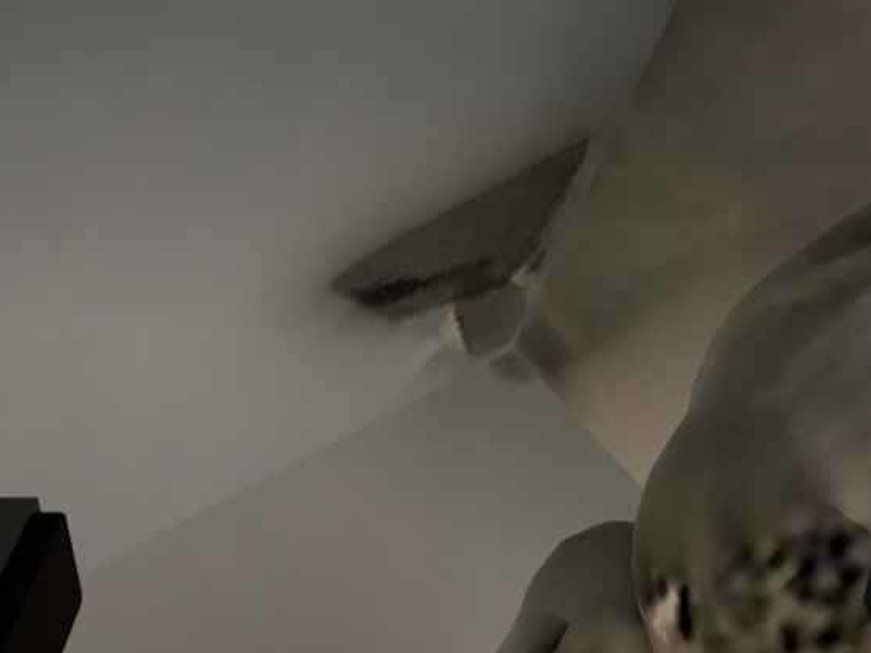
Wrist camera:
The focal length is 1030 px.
side offset from the jaws to point column 807, row 374: 15 centimeters to the right
point column 740, row 486 left-right relation to gripper: right
forward TCP travel left to point column 740, row 486: 23 centimeters
remaining TCP advance to point column 807, row 374: 27 centimeters
